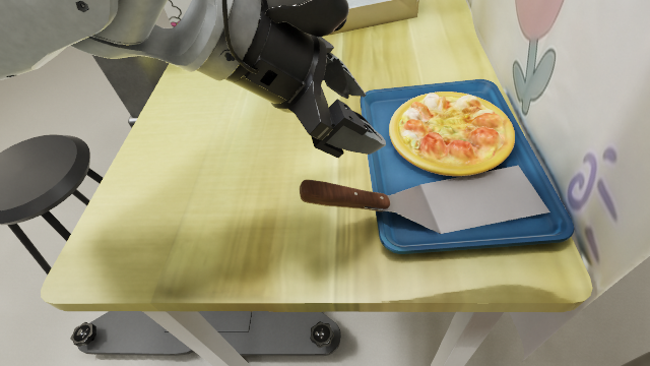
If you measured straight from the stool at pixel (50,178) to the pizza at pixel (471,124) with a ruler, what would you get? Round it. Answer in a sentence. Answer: The stool at pixel (50,178) and the pizza at pixel (471,124) are 104 centimetres apart.
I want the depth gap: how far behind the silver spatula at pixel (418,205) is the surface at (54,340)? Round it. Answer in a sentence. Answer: Relative to the camera, the surface at (54,340) is deeper than the silver spatula at pixel (418,205) by 71 centimetres.
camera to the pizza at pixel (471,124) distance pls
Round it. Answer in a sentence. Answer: The camera is separated from the pizza at pixel (471,124) by 52 centimetres.
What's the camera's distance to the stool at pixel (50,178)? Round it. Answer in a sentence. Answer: Along the camera's viewing axis, the stool at pixel (50,178) is 97 centimetres out.
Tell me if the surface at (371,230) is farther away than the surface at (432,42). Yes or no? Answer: no
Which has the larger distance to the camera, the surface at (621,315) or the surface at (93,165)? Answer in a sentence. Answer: Of the surface at (621,315) and the surface at (93,165), the one sitting further away is the surface at (93,165).
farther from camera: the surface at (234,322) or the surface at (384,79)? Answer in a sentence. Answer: Comparing the surface at (384,79) and the surface at (234,322), the more distant object is the surface at (234,322).
